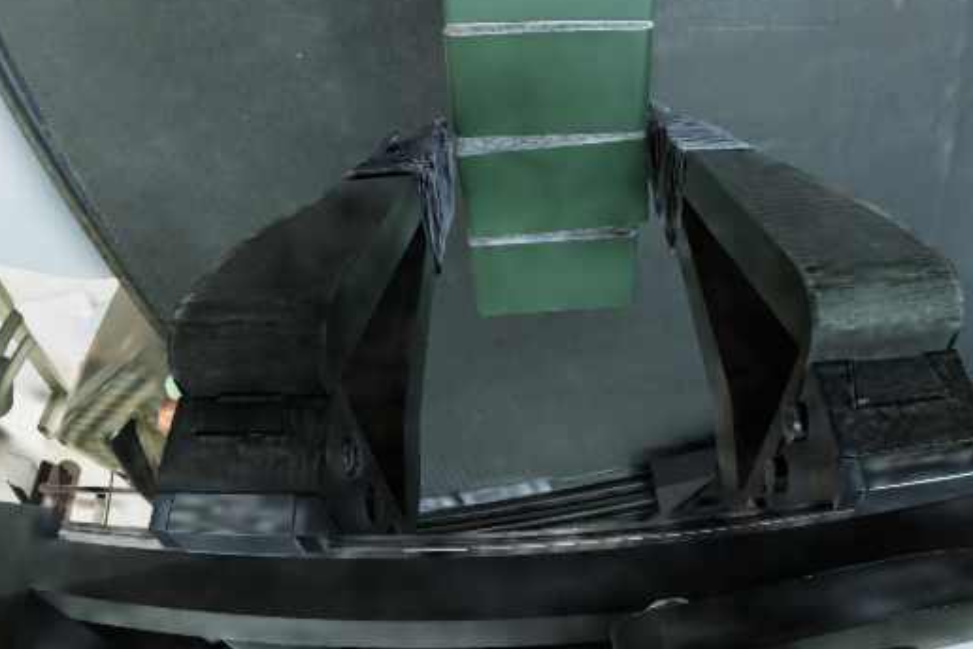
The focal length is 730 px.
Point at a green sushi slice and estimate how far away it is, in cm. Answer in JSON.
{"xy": [564, 168], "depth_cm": 14.0}
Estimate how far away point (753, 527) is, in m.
0.07
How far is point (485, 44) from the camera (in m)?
0.12
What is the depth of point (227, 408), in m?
0.07
